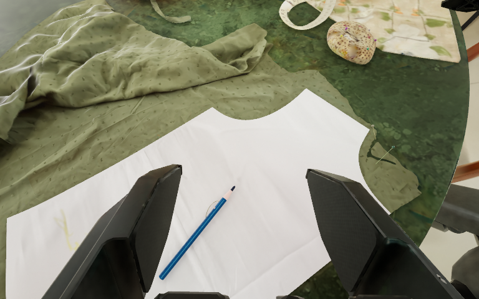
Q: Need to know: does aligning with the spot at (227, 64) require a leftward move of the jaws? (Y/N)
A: Y
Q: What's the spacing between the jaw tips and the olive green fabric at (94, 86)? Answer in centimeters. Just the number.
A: 34.3
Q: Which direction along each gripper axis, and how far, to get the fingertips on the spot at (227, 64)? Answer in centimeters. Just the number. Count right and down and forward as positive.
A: -2.1, -2.0, 30.7
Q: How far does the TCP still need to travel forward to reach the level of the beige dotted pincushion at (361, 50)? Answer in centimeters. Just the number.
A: 29.4
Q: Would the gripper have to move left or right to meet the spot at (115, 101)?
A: left
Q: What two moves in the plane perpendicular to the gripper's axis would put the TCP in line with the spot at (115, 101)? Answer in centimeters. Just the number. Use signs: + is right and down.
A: -19.9, 3.0
